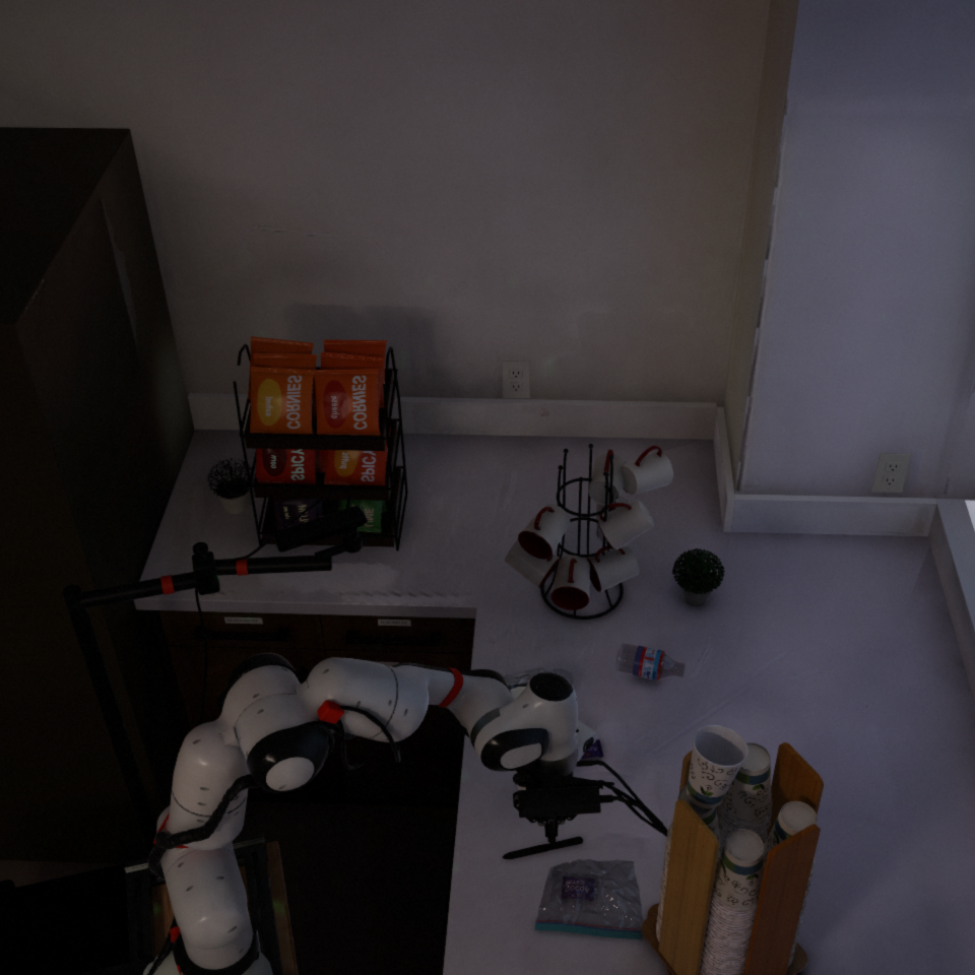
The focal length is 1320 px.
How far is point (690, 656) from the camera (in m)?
2.847
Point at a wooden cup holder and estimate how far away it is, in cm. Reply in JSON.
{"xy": [687, 931], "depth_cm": 216.3}
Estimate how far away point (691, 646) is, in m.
2.869
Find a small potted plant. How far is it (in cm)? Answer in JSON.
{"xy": [700, 591], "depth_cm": 292.8}
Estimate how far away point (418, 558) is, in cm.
308.8
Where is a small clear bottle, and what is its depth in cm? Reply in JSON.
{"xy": [628, 664], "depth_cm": 277.0}
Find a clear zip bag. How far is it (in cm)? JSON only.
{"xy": [599, 891], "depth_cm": 238.9}
